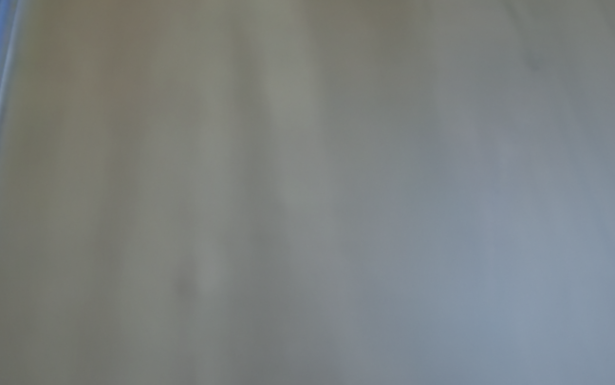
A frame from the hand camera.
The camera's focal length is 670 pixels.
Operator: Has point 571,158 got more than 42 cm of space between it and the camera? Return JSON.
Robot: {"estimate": false}
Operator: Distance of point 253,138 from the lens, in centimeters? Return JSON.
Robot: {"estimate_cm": 23.6}
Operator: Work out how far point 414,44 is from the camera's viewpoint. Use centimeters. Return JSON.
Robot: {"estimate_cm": 25.0}
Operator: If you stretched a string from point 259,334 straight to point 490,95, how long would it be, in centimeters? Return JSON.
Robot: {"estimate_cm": 11.3}
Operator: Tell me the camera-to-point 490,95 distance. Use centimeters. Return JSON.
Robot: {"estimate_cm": 23.1}
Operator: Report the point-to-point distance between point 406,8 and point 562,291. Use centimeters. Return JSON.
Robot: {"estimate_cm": 12.7}
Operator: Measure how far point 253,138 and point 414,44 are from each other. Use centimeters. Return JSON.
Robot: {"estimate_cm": 7.0}
